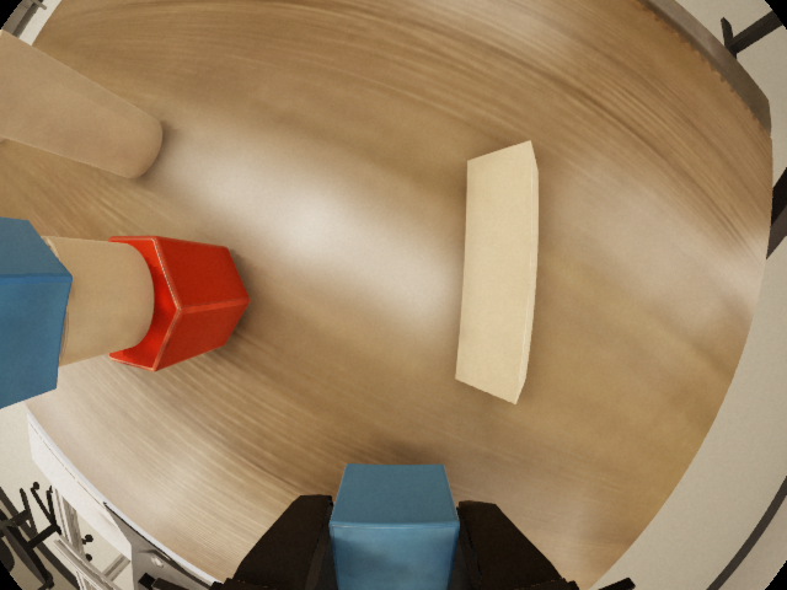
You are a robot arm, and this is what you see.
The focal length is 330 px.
* **fingertip-to-wooden triangular prism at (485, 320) distance:** 0.067 metres
